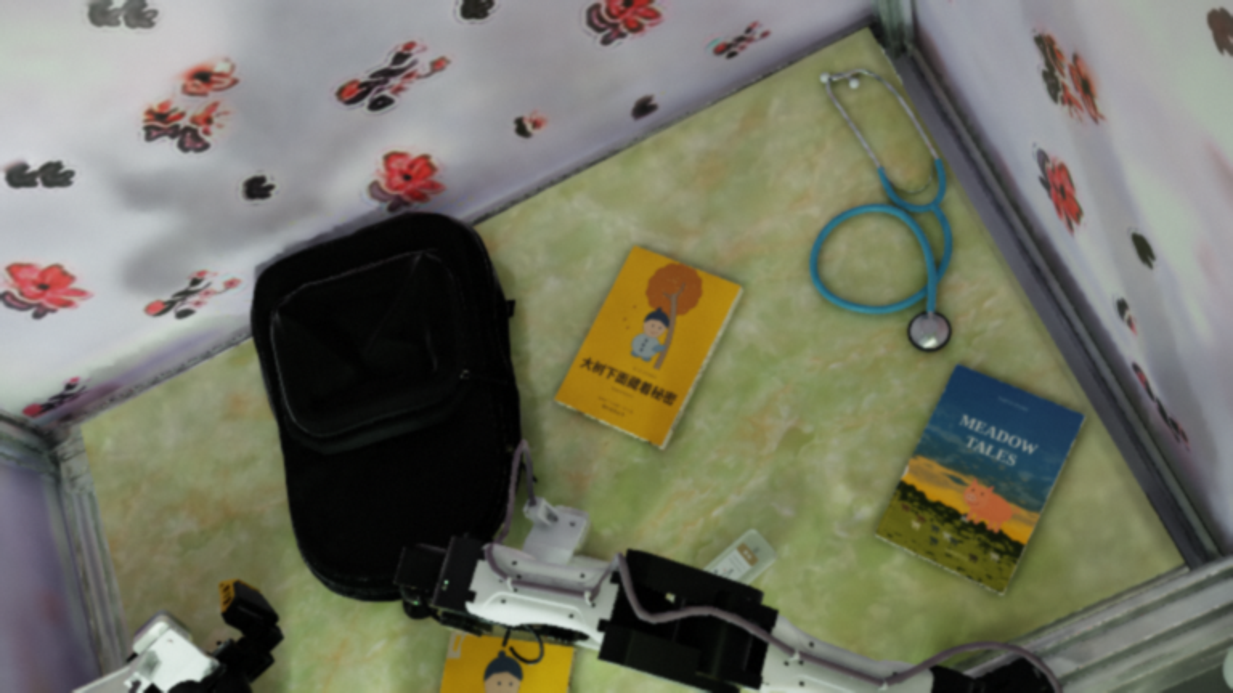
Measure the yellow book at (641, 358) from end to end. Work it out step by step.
True span ≈ 20.7 cm
Edges: (608, 426), (687, 266)
Apparent span = √((687 - 608)² + (426 - 266)²) = 178 px
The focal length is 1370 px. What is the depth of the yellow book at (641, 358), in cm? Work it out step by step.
Depth = focal length · true span / apparent span = 1370 · 20.7 / 178 = 159.3 cm
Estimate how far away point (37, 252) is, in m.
1.471
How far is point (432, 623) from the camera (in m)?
1.524
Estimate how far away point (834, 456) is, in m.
1.468
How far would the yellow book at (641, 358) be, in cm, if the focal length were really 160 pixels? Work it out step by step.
Depth = focal length · true span / apparent span = 160 · 20.7 / 178 = 18.6 cm
